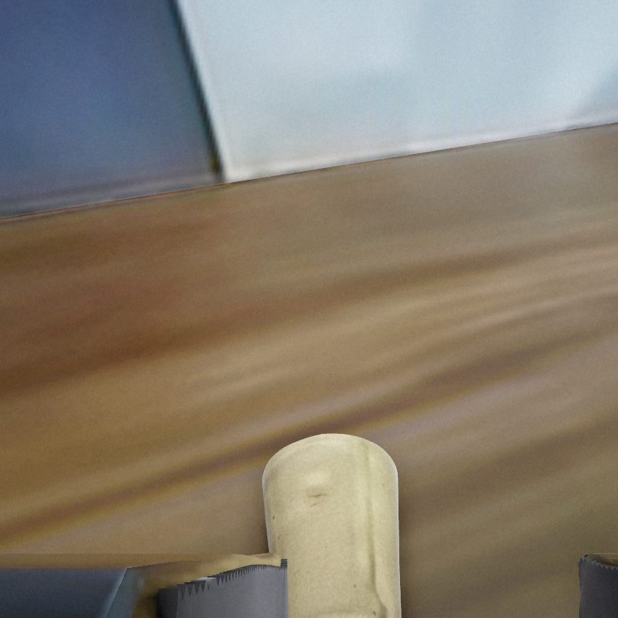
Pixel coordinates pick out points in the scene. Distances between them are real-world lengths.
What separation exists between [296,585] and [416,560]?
3.0 centimetres

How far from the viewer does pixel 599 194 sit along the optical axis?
0.262m

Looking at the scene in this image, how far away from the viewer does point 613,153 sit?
0.291 metres

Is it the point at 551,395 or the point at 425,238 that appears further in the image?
the point at 425,238

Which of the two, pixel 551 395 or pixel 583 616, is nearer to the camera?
pixel 583 616

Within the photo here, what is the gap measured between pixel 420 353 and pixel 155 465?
6.2 cm

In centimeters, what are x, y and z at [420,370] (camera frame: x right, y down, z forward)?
(2.3, 1.3, 18.3)

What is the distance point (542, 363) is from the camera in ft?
0.616

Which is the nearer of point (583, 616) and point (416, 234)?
point (583, 616)

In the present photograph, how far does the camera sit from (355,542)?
0.119 m

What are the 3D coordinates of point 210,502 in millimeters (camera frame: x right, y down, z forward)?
(-16, 32, 148)

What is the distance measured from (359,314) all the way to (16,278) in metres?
0.078

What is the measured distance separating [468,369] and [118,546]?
0.265ft

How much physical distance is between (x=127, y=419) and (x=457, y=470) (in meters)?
0.060

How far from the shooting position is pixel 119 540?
0.457ft

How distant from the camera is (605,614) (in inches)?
3.16

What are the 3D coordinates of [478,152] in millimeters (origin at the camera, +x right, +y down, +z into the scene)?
(54, -50, 285)

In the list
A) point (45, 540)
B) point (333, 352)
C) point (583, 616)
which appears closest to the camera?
point (583, 616)

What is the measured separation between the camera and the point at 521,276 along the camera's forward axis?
0.218 metres

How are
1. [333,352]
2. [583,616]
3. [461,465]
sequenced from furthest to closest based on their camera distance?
[333,352], [461,465], [583,616]

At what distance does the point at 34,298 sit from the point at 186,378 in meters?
0.045

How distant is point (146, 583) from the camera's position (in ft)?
0.065

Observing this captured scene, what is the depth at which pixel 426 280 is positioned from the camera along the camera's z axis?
214 mm
